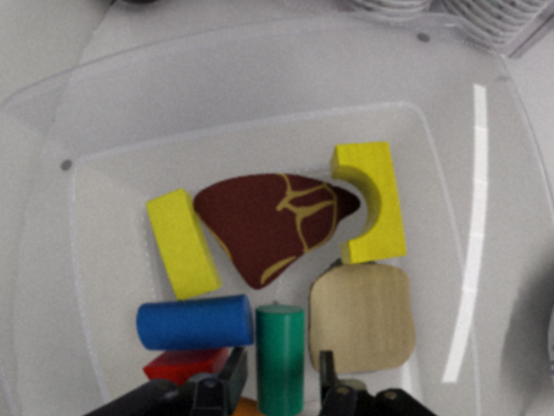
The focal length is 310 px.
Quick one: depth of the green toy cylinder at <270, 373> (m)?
0.136 metres.
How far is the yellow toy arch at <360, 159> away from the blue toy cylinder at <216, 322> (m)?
0.114 metres.
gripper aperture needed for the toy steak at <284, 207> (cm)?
6.8 centimetres.
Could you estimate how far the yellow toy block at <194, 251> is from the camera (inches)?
6.2 inches.
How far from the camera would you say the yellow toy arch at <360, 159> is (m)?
0.162 metres.
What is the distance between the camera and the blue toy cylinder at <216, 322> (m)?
0.138 metres.
